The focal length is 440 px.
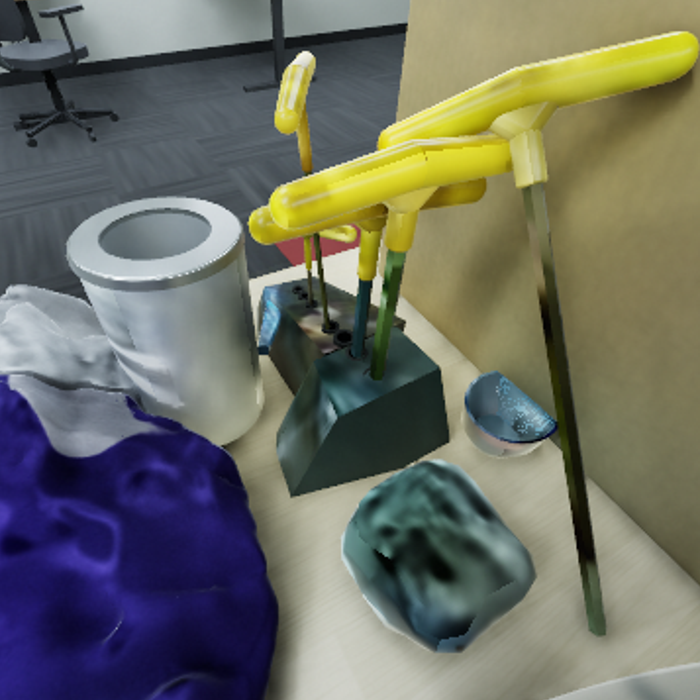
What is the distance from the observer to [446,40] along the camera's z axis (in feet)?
0.948

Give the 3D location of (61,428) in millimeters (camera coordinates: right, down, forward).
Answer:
(-144, 39, 209)

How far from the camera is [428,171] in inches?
7.28

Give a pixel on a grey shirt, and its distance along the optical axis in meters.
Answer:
(44, 344), 0.242 meters

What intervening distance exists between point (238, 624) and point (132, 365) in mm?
152

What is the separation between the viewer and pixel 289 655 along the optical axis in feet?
0.788

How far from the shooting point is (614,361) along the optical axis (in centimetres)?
27.2

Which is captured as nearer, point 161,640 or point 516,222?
point 161,640

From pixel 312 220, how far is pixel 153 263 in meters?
0.095

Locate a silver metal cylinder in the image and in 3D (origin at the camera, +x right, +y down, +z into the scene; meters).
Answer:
(202, 353), at (-0.087, 0.002, 0.252)

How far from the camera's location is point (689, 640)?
26.3 centimetres

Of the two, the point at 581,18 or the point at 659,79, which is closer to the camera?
the point at 659,79

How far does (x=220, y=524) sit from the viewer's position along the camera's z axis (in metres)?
0.232

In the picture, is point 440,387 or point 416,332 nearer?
point 440,387

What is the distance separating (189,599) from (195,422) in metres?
0.118

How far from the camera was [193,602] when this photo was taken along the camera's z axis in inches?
7.82

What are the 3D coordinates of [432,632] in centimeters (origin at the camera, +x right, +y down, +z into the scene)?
(3.6, 12.9, 21.0)

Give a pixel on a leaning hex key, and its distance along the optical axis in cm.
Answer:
(602,71), 18.3 cm

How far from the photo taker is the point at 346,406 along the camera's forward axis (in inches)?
10.67

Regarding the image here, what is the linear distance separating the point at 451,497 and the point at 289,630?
0.117 meters
